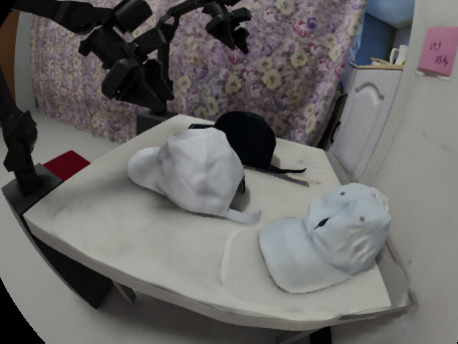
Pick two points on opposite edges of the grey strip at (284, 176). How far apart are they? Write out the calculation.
True size ≈ 15.6 cm
Edges: (255, 167), (309, 185)
Size in the image = √((309 - 255)² + (185 - 167)²) = 57 px
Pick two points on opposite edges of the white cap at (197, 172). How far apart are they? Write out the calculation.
True size ≈ 15.6 cm
Edges: (189, 210), (208, 127)
Size in the image = √((208 - 189)² + (210 - 127)²) = 85 px
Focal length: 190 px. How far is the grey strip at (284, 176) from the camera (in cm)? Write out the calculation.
Depth = focal length × true size / size in the image = 190 × 15.6 / 57 = 52.0 cm
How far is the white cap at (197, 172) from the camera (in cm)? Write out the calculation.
Depth = focal length × true size / size in the image = 190 × 15.6 / 85 = 34.9 cm
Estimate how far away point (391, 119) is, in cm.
48.5
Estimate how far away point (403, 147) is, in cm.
41.2
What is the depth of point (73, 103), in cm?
121.1
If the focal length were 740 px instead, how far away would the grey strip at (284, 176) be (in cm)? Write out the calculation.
Depth = focal length × true size / size in the image = 740 × 15.6 / 57 = 202.5 cm
